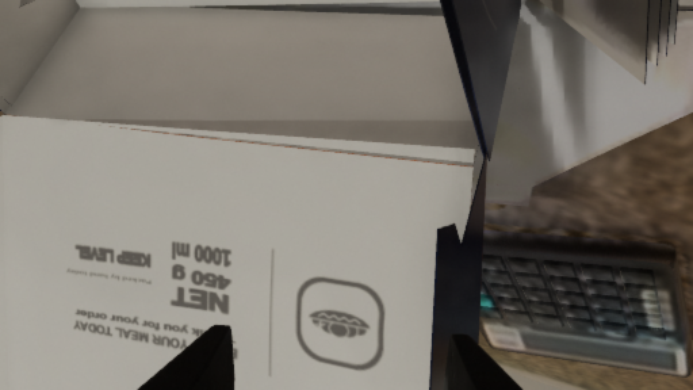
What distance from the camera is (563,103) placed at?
254 millimetres

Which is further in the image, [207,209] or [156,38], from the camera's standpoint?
[156,38]

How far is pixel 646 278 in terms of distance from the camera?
0.333 meters

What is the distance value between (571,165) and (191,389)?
23.2 cm

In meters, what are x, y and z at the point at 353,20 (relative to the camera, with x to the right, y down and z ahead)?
(0.003, -0.060, 0.237)

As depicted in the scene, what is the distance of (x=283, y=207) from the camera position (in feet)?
0.713

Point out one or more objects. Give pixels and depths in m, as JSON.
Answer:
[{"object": "calculator", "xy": [608, 320], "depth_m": 0.380}]

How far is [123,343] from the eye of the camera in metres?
0.248

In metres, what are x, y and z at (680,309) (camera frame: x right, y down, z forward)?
(0.172, 0.059, 0.352)

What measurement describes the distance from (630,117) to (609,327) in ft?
0.578

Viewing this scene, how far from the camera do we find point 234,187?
223 mm

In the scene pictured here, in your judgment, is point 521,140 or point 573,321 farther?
point 573,321

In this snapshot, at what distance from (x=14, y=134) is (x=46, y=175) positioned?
0.81 inches

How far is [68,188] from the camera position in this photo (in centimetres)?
24.9

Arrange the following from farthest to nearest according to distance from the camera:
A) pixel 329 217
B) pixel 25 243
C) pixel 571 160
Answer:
1. pixel 571 160
2. pixel 25 243
3. pixel 329 217

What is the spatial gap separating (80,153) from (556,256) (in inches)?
9.12

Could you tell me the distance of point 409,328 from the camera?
0.207 meters

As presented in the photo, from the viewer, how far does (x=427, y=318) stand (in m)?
0.204
